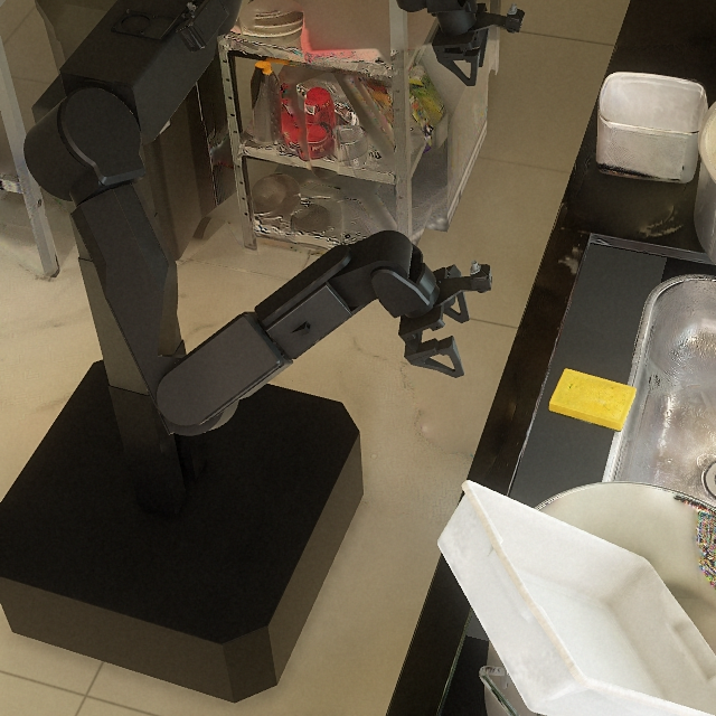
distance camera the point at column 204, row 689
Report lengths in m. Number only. 2.68
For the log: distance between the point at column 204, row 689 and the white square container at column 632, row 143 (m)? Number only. 1.28
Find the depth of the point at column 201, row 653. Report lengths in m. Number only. 2.58
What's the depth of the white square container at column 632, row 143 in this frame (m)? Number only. 2.29
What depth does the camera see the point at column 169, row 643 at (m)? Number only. 2.60
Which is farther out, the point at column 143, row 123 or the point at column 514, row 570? point at column 143, row 123
